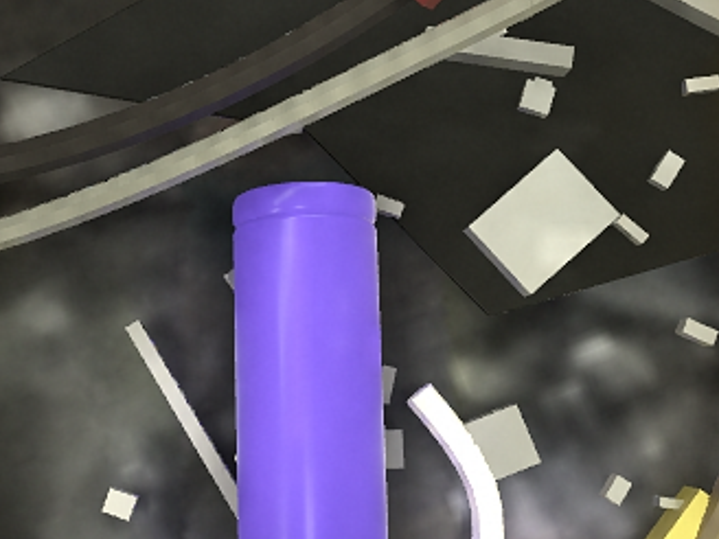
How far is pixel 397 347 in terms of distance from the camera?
0.109 m

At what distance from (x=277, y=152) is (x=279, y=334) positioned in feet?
0.106

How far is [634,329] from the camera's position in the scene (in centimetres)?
11.3

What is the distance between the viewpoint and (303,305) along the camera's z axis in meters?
0.090

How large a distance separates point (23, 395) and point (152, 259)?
0.025 metres

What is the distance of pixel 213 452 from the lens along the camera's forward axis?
0.328 ft

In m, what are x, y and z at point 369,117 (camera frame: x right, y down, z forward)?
(0.001, -0.021, 0.112)

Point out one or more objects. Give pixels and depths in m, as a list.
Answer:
- off-white cable (110, 196): 0.077 m
- black cable (55, 147): 0.078 m
- purple cylindrical battery (312, 509): 0.086 m

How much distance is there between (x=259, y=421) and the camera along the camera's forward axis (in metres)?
0.089

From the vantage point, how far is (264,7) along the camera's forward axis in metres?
0.113

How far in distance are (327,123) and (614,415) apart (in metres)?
0.055

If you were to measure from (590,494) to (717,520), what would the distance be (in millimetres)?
15

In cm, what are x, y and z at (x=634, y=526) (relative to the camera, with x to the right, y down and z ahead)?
(3.6, 3.4, 10.9)

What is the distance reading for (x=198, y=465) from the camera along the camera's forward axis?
0.337 ft

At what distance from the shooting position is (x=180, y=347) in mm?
105
